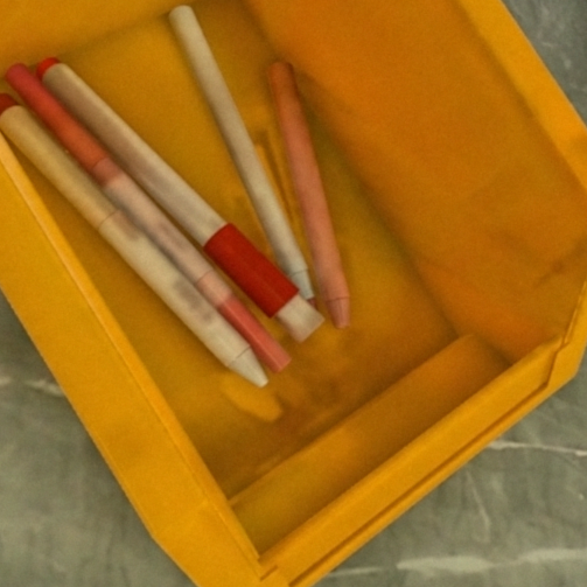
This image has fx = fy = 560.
Q1. Judge whether the point at column 175, row 55 lies more than 40 cm away from the camera.
A1. No

Q2. Distance of the salmon pen at column 321, row 217 from the lens?
A2. About 18.0 cm

Q3. Which is more close to camera, the point at column 388, row 515 or the white pen at column 196, row 47?
A3. The point at column 388, row 515

